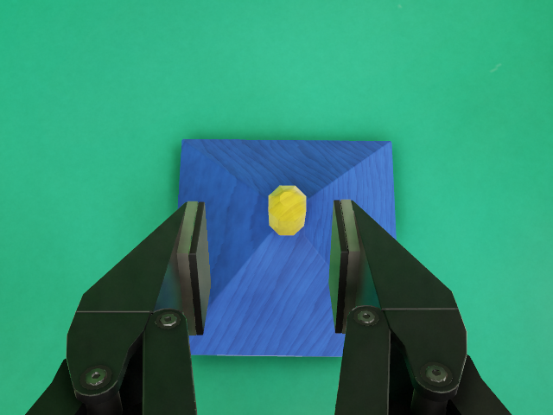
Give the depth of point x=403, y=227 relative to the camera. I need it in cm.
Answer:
It's about 27.0 cm away.
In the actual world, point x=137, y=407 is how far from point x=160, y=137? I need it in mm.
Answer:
Estimated: 195 mm.
